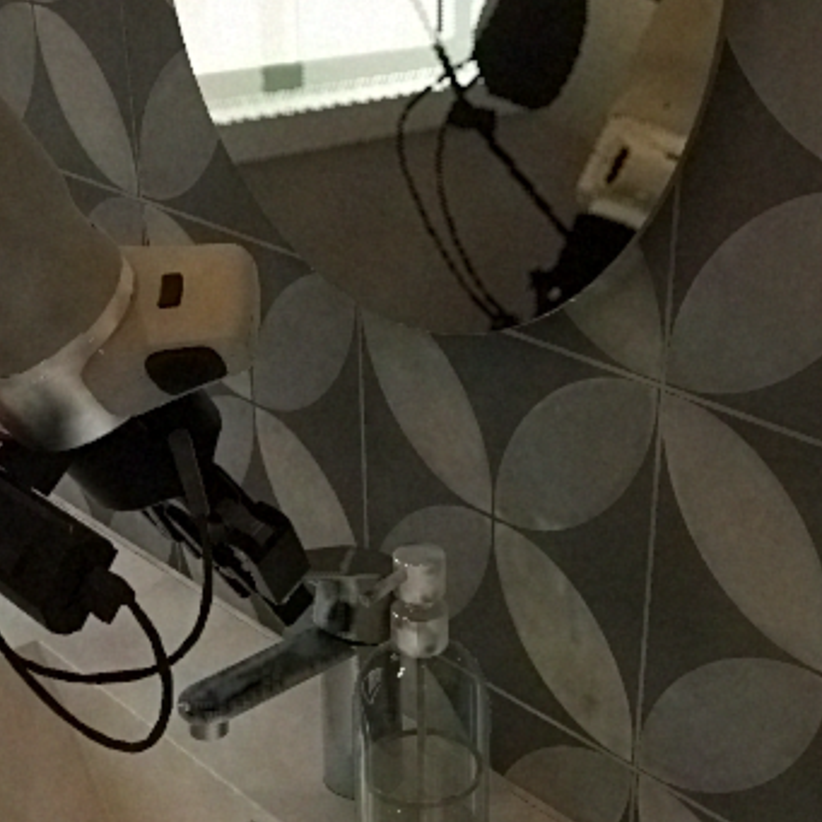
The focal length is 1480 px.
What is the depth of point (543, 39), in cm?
66.5
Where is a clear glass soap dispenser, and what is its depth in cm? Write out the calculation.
Position in the image: (432, 729)
Edge pixels: (351, 713), (489, 713)
Apparent span = 489 - 351 = 138 px
True span ~ 7.3 cm
Distance = focal length * true span / apparent span = 1480 * 7.3 / 138 = 78.3 cm
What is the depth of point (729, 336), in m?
0.66
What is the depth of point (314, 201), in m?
0.82
